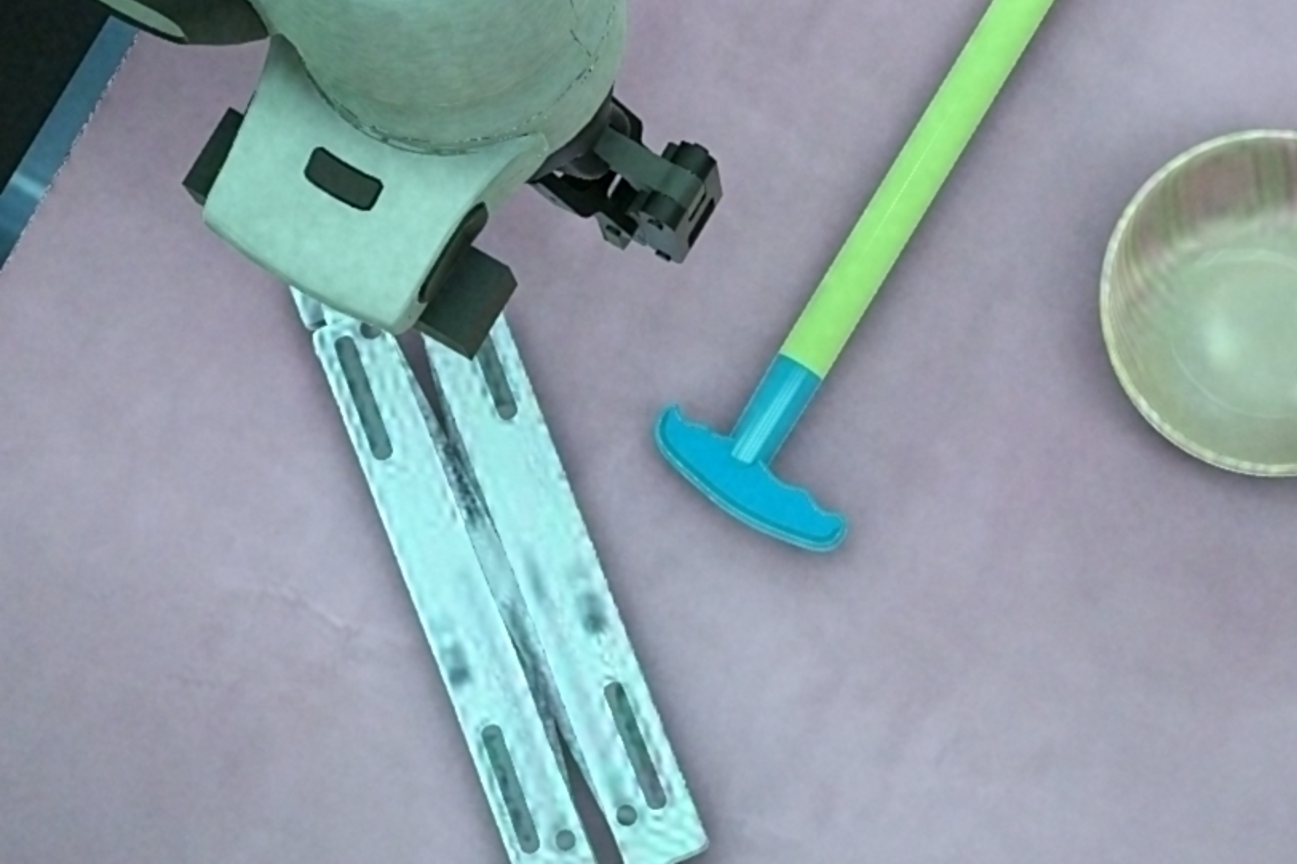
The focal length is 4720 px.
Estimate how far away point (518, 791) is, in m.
1.627
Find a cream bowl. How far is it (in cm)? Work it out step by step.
Pixel: (1280, 243)
Edge pixels: (1274, 128), (1274, 475)
Apparent size = 475 − 128 = 347 px
Physical size ≈ 12.1 cm
Distance = focal length × physical size ÷ apparent size = 4720 × 12.1 ÷ 347 = 164.6 cm
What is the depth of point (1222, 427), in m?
1.655
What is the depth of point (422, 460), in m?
1.651
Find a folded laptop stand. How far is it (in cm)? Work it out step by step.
Pixel: (479, 523)
Edge pixels: (414, 601), (588, 533)
Apparent size = √((588 − 414)² + (601 − 533)²) = 187 px
Physical size ≈ 6.5 cm
Distance = focal length × physical size ÷ apparent size = 4720 × 6.5 ÷ 187 = 164.1 cm
